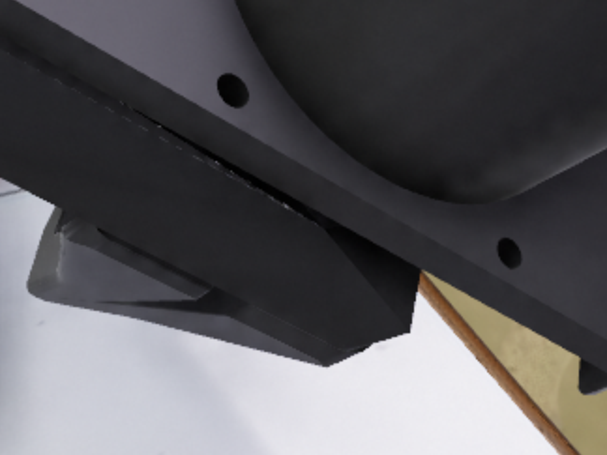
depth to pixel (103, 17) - 13.1cm
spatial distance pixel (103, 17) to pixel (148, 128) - 1.3cm
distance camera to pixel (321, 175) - 14.1cm
